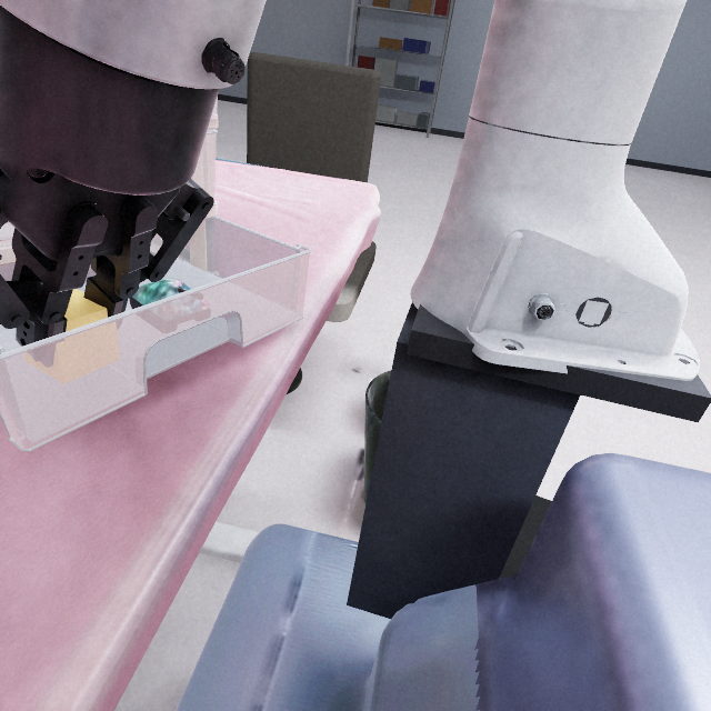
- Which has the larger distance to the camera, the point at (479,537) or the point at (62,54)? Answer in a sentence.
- The point at (479,537) sits farther back.
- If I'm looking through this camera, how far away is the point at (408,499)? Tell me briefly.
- 46.0 centimeters or so.
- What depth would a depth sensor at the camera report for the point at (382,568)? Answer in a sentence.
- It's 51.7 centimeters away.
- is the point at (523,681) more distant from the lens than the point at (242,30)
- Yes.
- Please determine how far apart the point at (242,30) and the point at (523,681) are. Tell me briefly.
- Around 34.1 centimeters.
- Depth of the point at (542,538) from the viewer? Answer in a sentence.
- I'd say 29.8 centimeters.
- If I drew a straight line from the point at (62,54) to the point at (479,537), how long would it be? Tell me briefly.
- Estimated: 45.3 centimeters.
